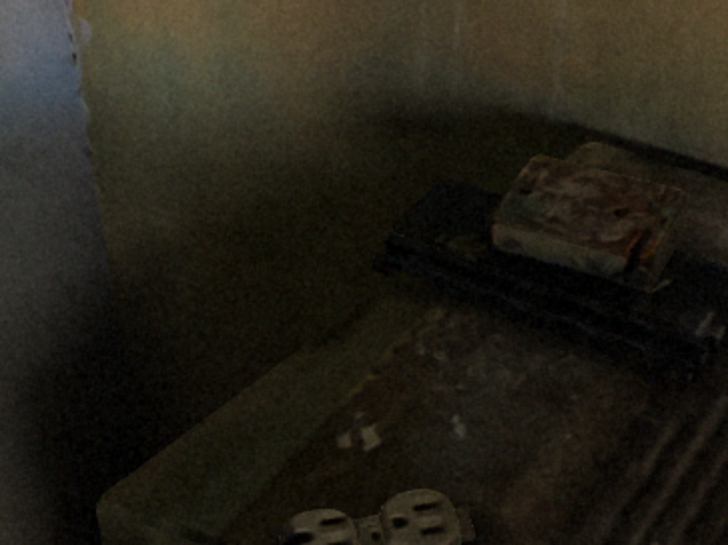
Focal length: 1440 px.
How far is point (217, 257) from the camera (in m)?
1.078
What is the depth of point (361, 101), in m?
0.926
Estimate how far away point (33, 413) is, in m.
1.132
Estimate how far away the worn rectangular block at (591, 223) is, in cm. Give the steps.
Physical size: about 9.1 cm
Edge pixels: (499, 198), (675, 246)
Apparent size = sqrt((675 - 499)^2 + (246 - 198)^2) = 182 px
Distance = focal length * physical size / apparent size = 1440 * 9.1 / 182 = 72.0 cm
